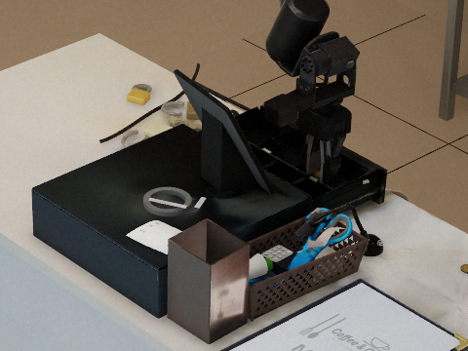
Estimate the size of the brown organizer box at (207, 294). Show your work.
Actual span ≈ 19.8 cm
Edges: (207, 343), (209, 219)
Apparent span = √((209 − 207)² + (343 − 219)²) = 124 px
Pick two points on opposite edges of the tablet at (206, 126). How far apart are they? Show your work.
Actual span ≈ 23.2 cm
Edges: (175, 69), (241, 189)
Apparent span = √((241 − 175)² + (189 − 69)²) = 137 px
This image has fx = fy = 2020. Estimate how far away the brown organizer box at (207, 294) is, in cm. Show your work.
Distance = focal length × actual span ÷ apparent span = 2020 × 19.8 ÷ 124 = 322.5 cm
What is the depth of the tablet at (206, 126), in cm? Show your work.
Distance = focal length × actual span ÷ apparent span = 2020 × 23.2 ÷ 137 = 342.1 cm
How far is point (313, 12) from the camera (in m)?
3.368
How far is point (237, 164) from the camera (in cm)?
337.0
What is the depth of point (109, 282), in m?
3.310
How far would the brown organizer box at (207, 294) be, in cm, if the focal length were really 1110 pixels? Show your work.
Distance = focal length × actual span ÷ apparent span = 1110 × 19.8 ÷ 124 = 177.2 cm
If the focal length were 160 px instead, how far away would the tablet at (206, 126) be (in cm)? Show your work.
Distance = focal length × actual span ÷ apparent span = 160 × 23.2 ÷ 137 = 27.1 cm
